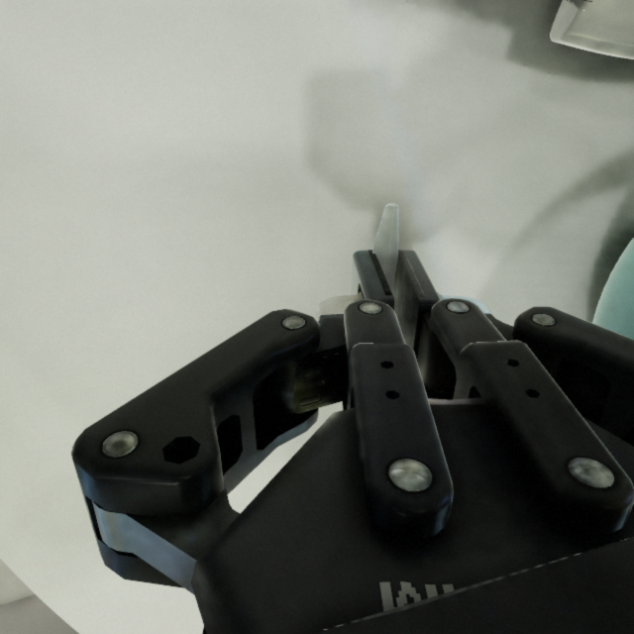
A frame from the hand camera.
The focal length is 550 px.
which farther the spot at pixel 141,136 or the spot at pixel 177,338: spot at pixel 177,338
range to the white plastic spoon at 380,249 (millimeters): 161
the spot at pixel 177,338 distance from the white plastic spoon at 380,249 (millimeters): 96
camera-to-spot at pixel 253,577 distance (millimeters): 69
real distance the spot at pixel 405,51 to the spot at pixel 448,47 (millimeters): 13
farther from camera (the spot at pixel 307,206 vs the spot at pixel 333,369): spot at pixel 307,206
